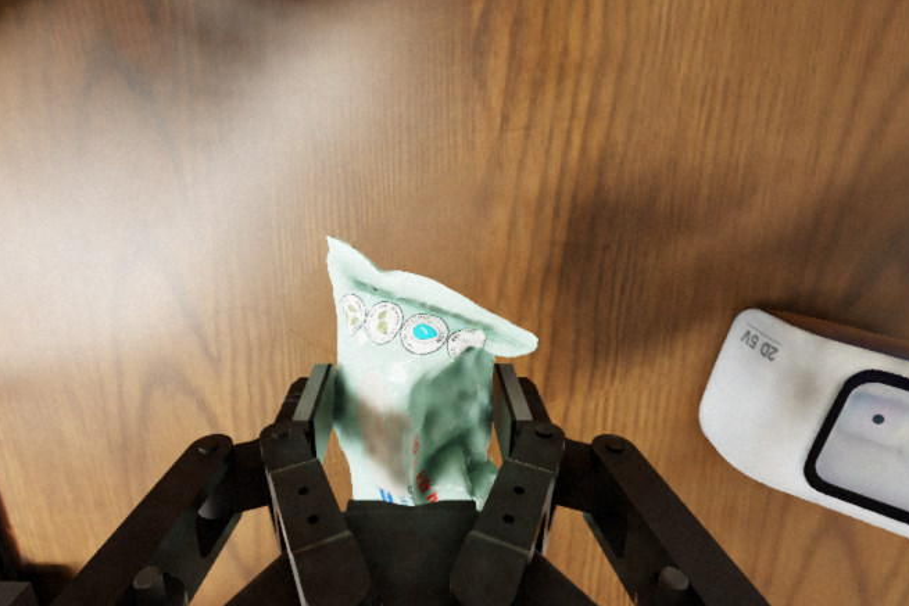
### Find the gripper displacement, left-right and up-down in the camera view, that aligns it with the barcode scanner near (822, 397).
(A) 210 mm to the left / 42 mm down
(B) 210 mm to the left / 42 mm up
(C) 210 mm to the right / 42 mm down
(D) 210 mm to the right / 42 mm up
C

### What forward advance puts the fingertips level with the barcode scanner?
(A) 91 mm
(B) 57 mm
B

